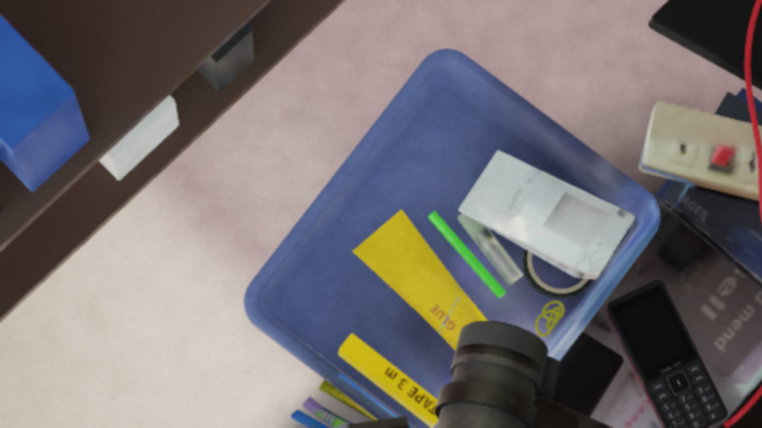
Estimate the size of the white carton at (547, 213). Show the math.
Real span ≈ 11.2 cm
Edges: (480, 175), (613, 251)
Apparent span = √((613 − 480)² + (251 − 175)²) = 153 px
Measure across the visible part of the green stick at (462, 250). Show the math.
Real span ≈ 7.9 cm
Edges: (431, 214), (502, 295)
Apparent span = √((502 − 431)² + (295 − 214)²) = 108 px
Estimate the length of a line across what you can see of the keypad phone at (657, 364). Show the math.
Real span ≈ 4.8 cm
Edges: (636, 375), (695, 346)
Apparent span = √((695 − 636)² + (375 − 346)²) = 66 px
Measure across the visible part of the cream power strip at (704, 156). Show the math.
Real span ≈ 5.3 cm
Edges: (697, 185), (715, 114)
Apparent span = √((715 − 697)² + (185 − 114)²) = 73 px
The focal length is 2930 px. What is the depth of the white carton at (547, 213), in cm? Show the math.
Distance from the camera = focal length × real span / apparent span = 2930 × 11.2 / 153 = 214.5 cm
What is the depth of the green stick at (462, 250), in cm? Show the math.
Distance from the camera = focal length × real span / apparent span = 2930 × 7.9 / 108 = 214.3 cm
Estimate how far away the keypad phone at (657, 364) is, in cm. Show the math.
Distance from the camera = focal length × real span / apparent span = 2930 × 4.8 / 66 = 213.1 cm
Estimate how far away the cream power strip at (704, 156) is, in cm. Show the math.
Distance from the camera = focal length × real span / apparent span = 2930 × 5.3 / 73 = 212.7 cm
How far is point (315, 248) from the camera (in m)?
2.151
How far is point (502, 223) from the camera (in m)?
2.137
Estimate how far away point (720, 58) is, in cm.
217.0
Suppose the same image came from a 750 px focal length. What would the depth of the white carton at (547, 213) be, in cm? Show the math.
Distance from the camera = focal length × real span / apparent span = 750 × 11.2 / 153 = 54.9 cm
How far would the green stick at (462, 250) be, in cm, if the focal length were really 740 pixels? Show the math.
Distance from the camera = focal length × real span / apparent span = 740 × 7.9 / 108 = 54.1 cm
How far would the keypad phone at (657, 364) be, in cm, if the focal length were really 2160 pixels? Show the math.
Distance from the camera = focal length × real span / apparent span = 2160 × 4.8 / 66 = 157.1 cm
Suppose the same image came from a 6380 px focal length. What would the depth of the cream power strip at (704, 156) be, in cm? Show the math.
Distance from the camera = focal length × real span / apparent span = 6380 × 5.3 / 73 = 463.2 cm
